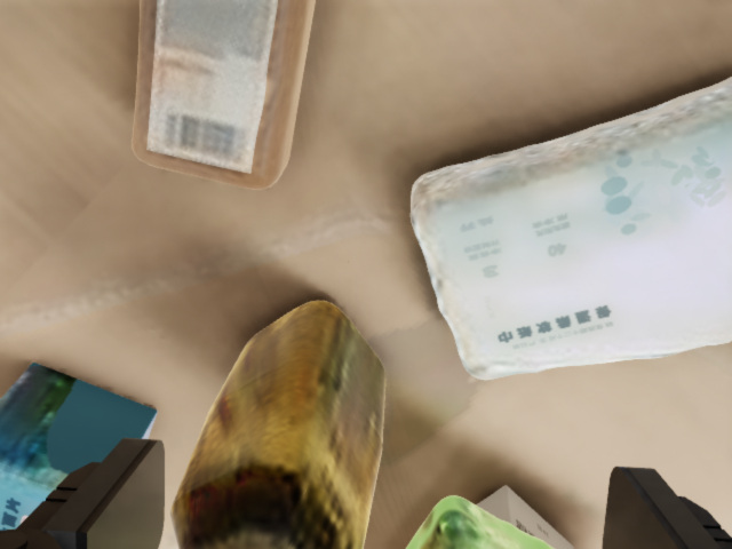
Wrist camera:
> the point at [299, 332] vs the bottle at [296, 477], which is further away
1. the bottle at [296, 477]
2. the point at [299, 332]
2. the point at [299, 332]
> Checking: how far is the point at [408, 150] from my camera right now?
1. 31.9 centimeters
2. 68.9 centimeters
3. 14.7 centimeters
1. 31.9 centimeters
> What is the Euclidean distance between the bottle at [296, 477] and the point at [173, 348]?
1. 36.4 centimeters
2. 23.5 centimeters
3. 56.5 centimeters
4. 15.1 centimeters
4. 15.1 centimeters
> Camera-to-point at [500, 500] range?
1. 38.8 centimeters
2. 119.4 centimeters
3. 22.1 centimeters
4. 68.1 centimeters
1. 38.8 centimeters
> hey which is further back, the point at [359, 41] or the point at [619, 404]
1. the point at [619, 404]
2. the point at [359, 41]
1. the point at [619, 404]
